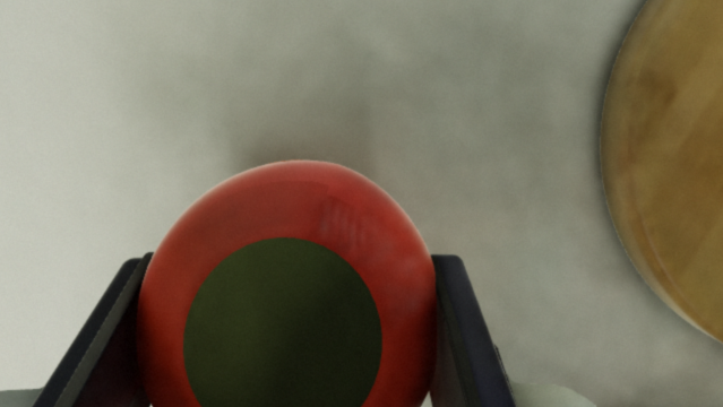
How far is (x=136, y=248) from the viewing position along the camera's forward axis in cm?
15.2

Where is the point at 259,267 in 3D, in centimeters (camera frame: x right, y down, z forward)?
(-1.6, 1.0, 6.7)

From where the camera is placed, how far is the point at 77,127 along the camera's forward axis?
0.146 meters

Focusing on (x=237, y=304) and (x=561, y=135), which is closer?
(x=237, y=304)

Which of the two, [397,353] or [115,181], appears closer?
[397,353]

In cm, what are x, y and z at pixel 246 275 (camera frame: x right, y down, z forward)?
(-1.8, 1.1, 6.7)

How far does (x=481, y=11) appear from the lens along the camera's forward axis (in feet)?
0.493

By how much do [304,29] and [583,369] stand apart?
0.158 metres

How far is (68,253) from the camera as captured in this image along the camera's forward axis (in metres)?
0.151

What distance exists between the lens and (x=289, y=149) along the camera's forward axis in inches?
5.97

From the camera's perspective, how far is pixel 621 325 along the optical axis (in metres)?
0.167

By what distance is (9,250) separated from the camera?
5.88 inches

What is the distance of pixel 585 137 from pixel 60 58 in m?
0.184

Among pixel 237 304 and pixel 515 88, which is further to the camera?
pixel 515 88

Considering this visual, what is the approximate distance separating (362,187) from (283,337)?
0.028 metres

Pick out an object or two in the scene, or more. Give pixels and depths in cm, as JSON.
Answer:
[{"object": "red toy tomato", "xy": [299, 321], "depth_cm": 6.7}]

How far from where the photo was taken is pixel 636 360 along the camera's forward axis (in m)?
0.169
